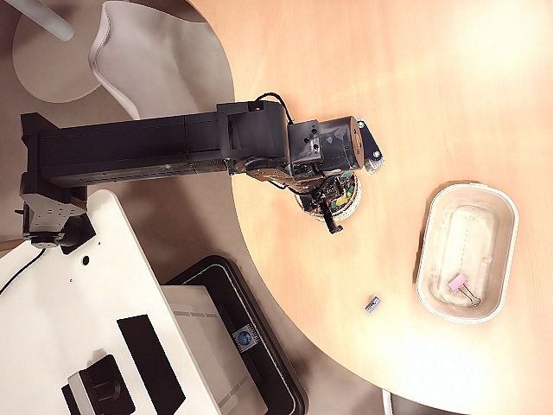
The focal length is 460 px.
Seen from the camera, the pink binder clip seen at (458, 279) lies at a depth of 0.668 m.
The z-distance from the camera to the clear box seen at (352, 207) is 0.699 m.
The direct distance between the pink binder clip seen at (458, 279) and the clear box seen at (352, 207) works out to 0.186 m.
The z-distance from the camera to point (548, 147) is 0.676 m.
The straight-line distance between the beige open container seen at (483, 242) and point (149, 193) is 1.318 m.
